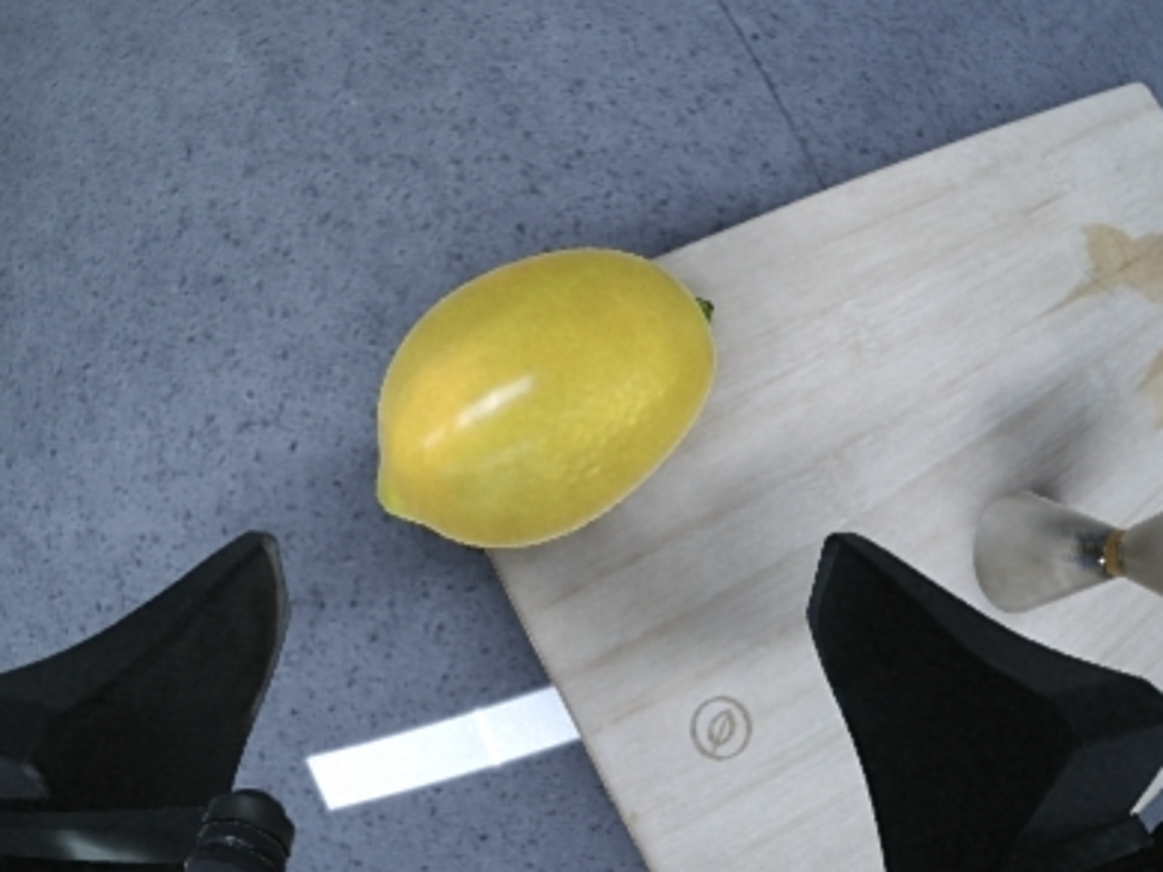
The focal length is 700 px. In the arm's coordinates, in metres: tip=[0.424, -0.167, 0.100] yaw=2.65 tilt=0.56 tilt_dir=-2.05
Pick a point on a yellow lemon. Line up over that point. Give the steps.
Yellow lemon: pixel (614, 346)
Going straight down, the gripper lands at: (547, 558)
Gap right in the picture ≈ 0.014 m
Gap up in the picture ≈ 0.045 m
Picture right, in the arm's axes = (cos(yaw), sin(yaw)) = (cos(2.65), sin(2.65)) = (-0.882, 0.472)
Picture up, in the arm's axes = (-sin(yaw), cos(yaw)) = (-0.472, -0.882)
Move = gap right × picture right + gap up × picture up = 0.014 × (-0.882, 0.472) + 0.045 × (-0.472, -0.882) = (-0.034, -0.033) m
New position = tip + move = (0.424, -0.167) + (-0.034, -0.033) = (0.390, -0.200) m
Length of the move = √((-0.034)² + (-0.033)²) = 0.047 m
Lined up before moving (within 0.02 m)? 0.047 ≥ 0.02, so no
